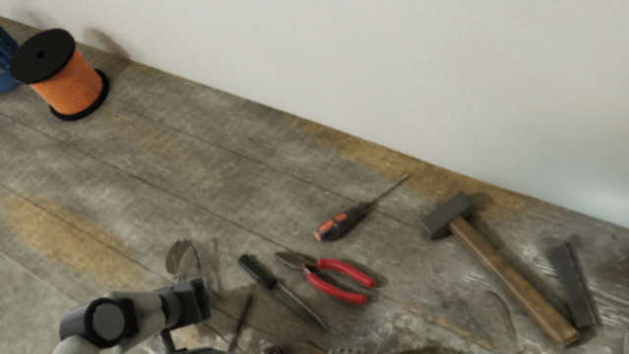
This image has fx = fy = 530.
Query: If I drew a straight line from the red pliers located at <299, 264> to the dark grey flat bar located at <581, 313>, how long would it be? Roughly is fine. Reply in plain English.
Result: Looks like 45 cm.
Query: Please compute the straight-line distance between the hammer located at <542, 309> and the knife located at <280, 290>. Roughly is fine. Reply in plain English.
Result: That's roughly 43 cm.
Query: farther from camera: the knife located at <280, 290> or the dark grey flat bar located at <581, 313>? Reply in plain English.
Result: The knife sits farther back.
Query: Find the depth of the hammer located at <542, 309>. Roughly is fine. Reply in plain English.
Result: Roughly 80 cm.
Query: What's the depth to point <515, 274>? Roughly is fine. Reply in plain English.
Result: Around 84 cm.
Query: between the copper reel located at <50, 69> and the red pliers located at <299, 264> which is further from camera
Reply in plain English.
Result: Farther: the copper reel
